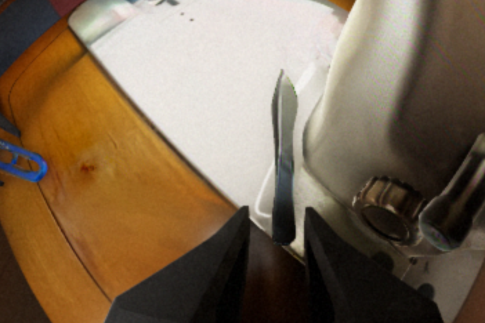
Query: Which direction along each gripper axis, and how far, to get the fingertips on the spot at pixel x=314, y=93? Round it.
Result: Right: 2cm; up: 4cm; forward: 7cm.
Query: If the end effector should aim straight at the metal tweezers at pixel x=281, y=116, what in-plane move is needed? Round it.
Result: Right: 0cm; up: 3cm.
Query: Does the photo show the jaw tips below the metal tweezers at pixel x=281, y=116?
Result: Yes.
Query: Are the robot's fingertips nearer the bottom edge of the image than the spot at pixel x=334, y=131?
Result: Yes.
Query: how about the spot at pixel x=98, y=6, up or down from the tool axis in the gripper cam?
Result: Up.
